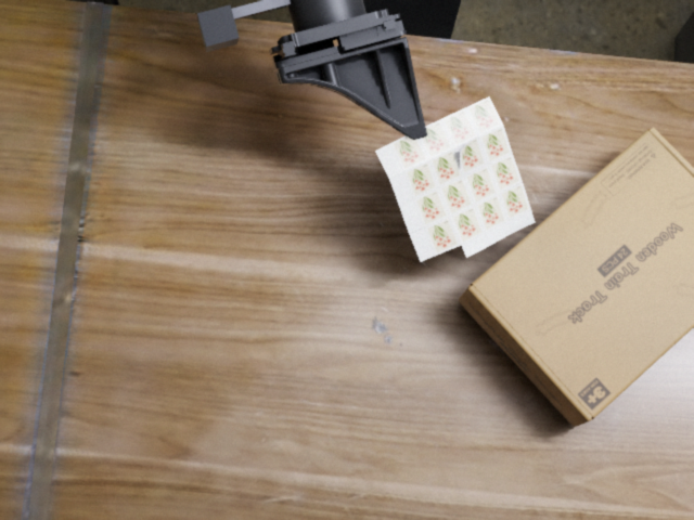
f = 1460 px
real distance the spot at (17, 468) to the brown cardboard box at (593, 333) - 0.48 m.
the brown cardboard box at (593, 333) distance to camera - 1.16 m.
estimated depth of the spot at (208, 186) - 1.25 m.
